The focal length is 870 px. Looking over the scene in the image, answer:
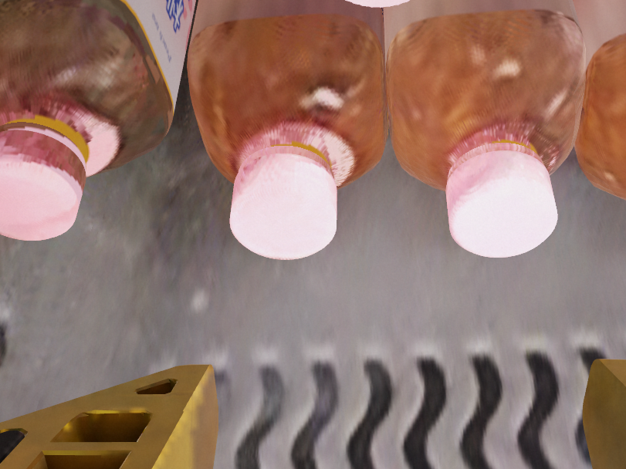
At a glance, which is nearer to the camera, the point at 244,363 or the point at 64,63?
the point at 64,63

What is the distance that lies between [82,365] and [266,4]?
0.167m

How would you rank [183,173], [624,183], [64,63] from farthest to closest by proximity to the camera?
1. [183,173]
2. [624,183]
3. [64,63]

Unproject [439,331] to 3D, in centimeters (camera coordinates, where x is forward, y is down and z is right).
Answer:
(36.7, 4.1, 5.4)

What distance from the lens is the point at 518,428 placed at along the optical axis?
338mm

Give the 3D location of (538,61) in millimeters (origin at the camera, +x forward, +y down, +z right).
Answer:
(310, -62, 81)

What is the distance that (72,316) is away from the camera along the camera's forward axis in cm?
37.9

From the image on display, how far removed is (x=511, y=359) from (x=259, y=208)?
130mm

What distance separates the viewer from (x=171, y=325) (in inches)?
15.14

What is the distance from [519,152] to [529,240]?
0.105ft

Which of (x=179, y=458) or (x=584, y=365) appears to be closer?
(x=179, y=458)

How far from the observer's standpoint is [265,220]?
0.998 ft

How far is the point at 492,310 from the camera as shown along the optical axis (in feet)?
1.214

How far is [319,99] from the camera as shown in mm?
314

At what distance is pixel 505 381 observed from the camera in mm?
351

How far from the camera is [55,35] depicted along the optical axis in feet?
1.009

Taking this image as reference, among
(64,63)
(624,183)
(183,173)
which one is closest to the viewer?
(64,63)

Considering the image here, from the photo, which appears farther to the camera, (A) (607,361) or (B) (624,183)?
(B) (624,183)

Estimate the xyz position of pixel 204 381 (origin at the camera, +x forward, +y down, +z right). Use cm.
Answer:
(13.8, 2.3, -1.7)

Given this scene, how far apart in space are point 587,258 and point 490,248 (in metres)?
0.087

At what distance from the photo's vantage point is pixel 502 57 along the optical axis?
0.310m

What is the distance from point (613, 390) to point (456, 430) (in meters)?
0.214
